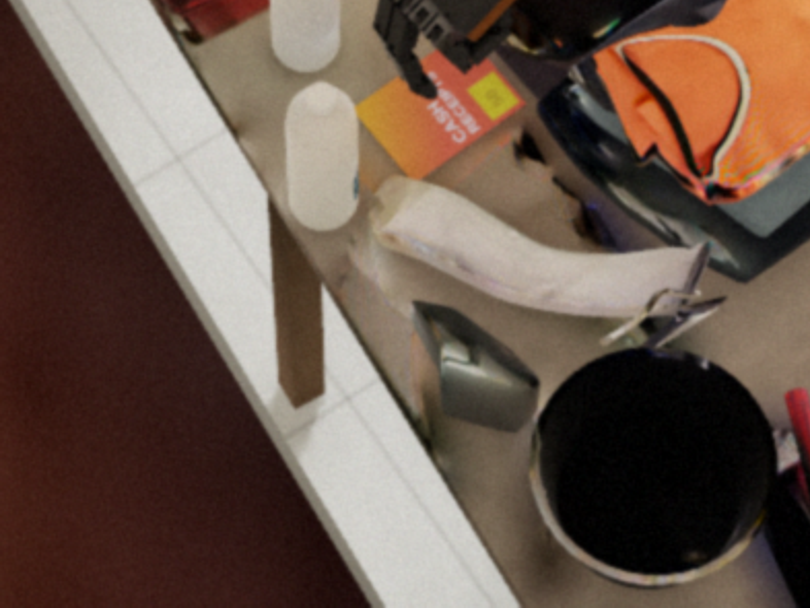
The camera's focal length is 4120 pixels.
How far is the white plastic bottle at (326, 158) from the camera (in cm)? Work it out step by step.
Real size: about 7.5 cm
Edge pixels: (287, 158), (358, 158)
Size in the image = 358 - 287 = 71 px
Depth = focal length * real size / size in the image = 4120 * 7.5 / 71 = 435.2 cm
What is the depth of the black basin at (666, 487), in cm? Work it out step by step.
Real size: about 25.5 cm
Edge pixels: (566, 379), (739, 552)
Size in the image = sqrt((739 - 566)^2 + (552 - 379)^2) = 245 px
Depth = focal length * real size / size in the image = 4120 * 25.5 / 245 = 428.8 cm
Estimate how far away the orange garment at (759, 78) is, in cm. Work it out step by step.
Real size: about 18.9 cm
Edge pixels: (723, 5), (800, 158)
Size in the image = sqrt((800 - 723)^2 + (158 - 5)^2) = 171 px
Depth = focal length * real size / size in the image = 4120 * 18.9 / 171 = 455.4 cm
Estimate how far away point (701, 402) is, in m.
4.349
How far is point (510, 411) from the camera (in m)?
4.310
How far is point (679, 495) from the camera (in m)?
4.356
